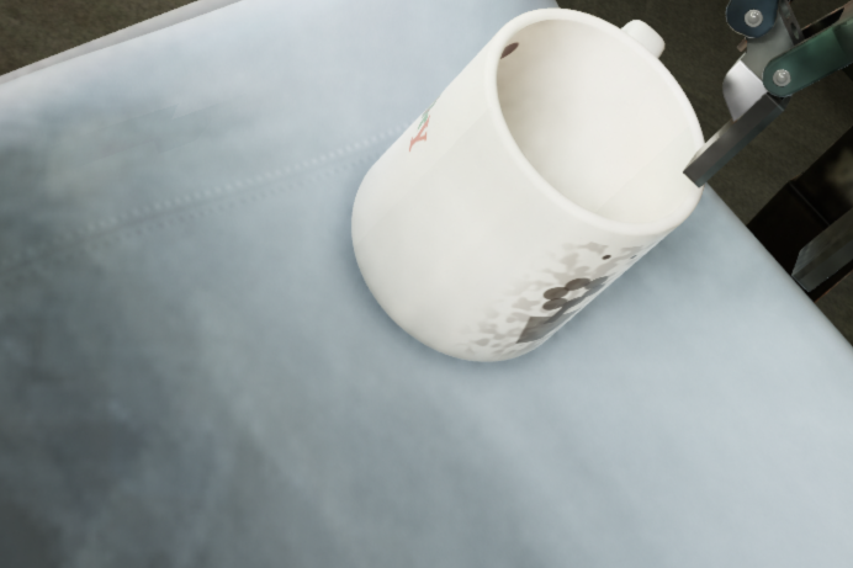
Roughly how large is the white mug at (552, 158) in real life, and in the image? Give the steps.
Physical size ≈ 13.3 cm
Endpoints: (382, 306), (662, 64)
Size in the image = sqrt((662 - 382)^2 + (306 - 64)^2) = 370 px
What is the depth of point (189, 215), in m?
0.394
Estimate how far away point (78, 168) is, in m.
0.370
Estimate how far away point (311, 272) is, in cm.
41.2
